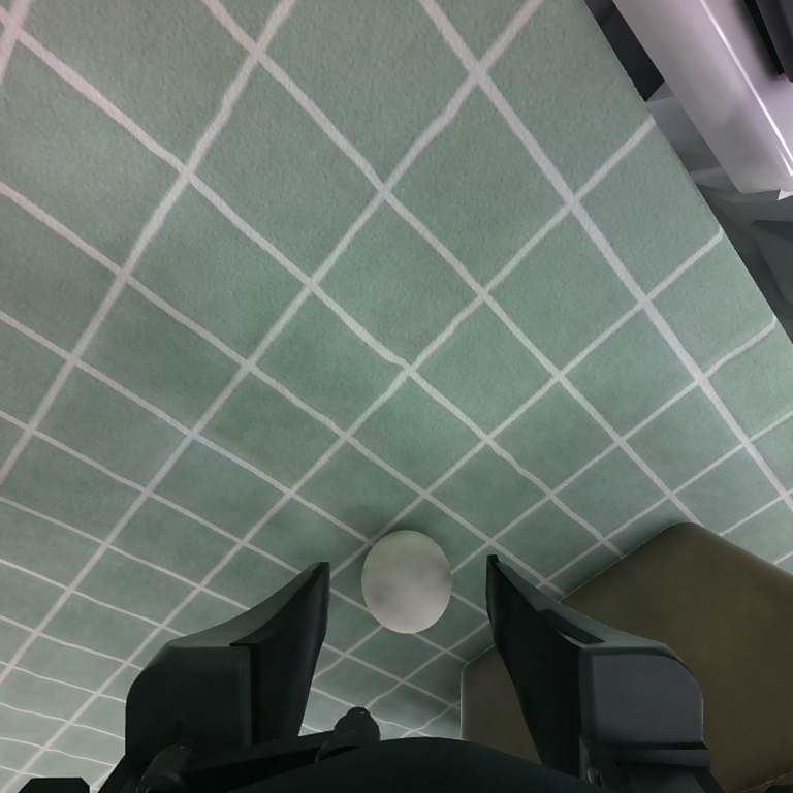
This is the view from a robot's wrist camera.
Q: How far is it, along the gripper's heading, from the fingertips to the spot at (412, 425)?
A: 11mm
Q: For the spot at (412, 425), what's the left/right correction for the gripper?
A: 3mm right
Q: What is the lateral distance, with direction, from the gripper tips to the spot at (476, 464)?
[A] 33mm left [B] 33mm right
A: B
Q: How far apart sideways are the gripper tips and the spot at (105, 691), and in what direction?
[A] 180mm left [B] 180mm right
A: A
